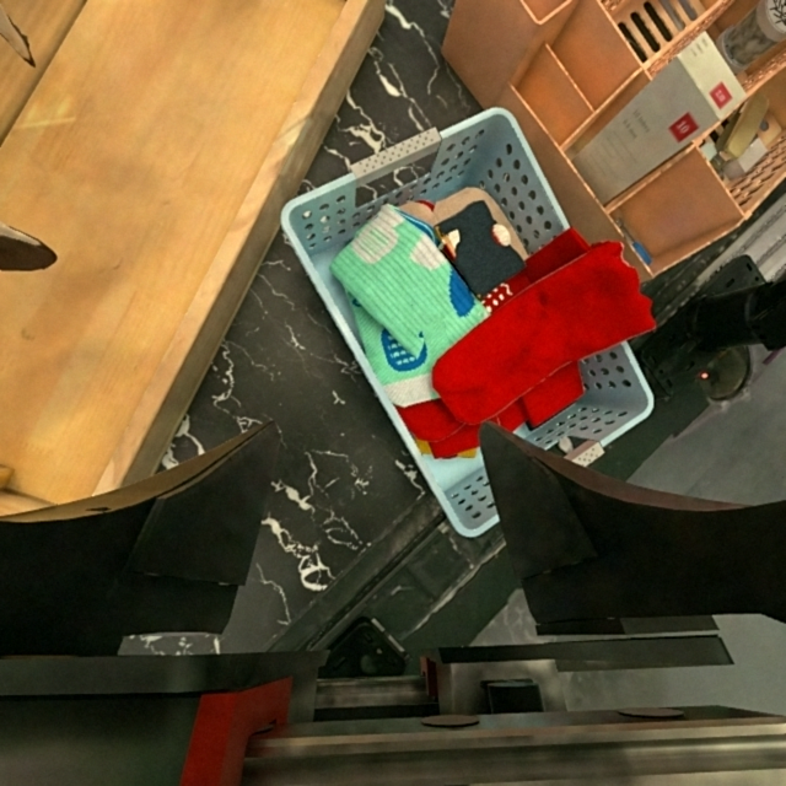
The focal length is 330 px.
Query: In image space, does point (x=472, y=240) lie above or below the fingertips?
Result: above
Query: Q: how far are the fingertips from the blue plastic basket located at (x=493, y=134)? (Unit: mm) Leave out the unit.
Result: 289
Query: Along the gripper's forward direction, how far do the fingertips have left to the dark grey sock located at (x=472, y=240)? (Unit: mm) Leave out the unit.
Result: 197
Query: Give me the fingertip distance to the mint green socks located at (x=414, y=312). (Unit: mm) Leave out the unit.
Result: 165
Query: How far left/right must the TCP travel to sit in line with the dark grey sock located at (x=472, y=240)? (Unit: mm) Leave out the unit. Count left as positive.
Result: -79
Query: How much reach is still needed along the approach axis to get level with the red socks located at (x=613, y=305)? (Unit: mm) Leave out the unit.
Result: 125
